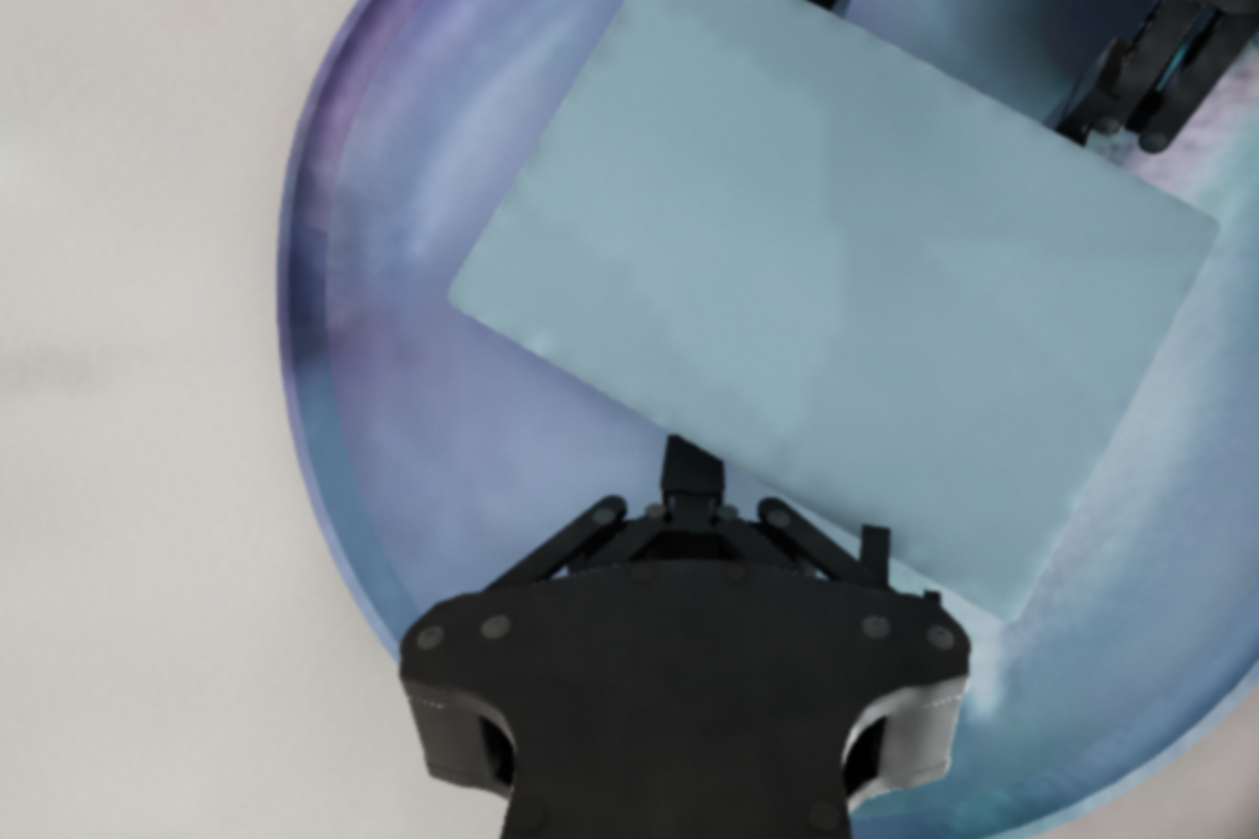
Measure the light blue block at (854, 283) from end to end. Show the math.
Real size: about 13.4 cm
Endpoints: (551, 122), (1120, 425)
Size in pixels = sqrt((1120 - 551)^2 + (425 - 122)^2) = 645 px
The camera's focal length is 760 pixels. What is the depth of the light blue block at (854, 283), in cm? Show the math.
Distance from the camera = focal length * real size / size in pixels = 760 * 13.4 / 645 = 15.8 cm
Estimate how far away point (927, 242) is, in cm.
15.9
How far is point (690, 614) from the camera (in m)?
0.123
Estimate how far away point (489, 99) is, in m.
0.196
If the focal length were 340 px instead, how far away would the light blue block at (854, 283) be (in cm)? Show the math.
Distance from the camera = focal length * real size / size in pixels = 340 * 13.4 / 645 = 7.1 cm
